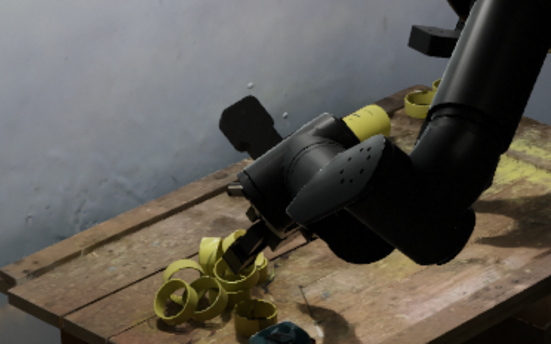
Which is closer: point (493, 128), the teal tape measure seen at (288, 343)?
point (493, 128)
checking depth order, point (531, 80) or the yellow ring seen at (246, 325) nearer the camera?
point (531, 80)
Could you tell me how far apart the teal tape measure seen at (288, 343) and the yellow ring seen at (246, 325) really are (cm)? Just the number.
9
